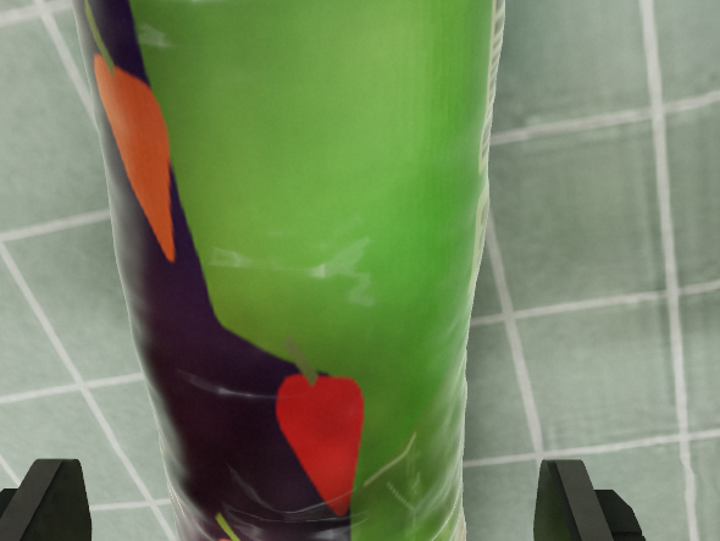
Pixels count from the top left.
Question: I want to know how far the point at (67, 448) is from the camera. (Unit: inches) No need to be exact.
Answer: 9 inches.

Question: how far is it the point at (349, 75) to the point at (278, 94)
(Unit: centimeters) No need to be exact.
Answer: 1 centimeter.

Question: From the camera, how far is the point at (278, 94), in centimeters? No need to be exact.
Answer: 10 centimeters.

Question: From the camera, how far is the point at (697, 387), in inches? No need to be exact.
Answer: 8 inches.

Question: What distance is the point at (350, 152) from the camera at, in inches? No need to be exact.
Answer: 4 inches.

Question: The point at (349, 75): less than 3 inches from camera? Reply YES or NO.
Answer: NO.

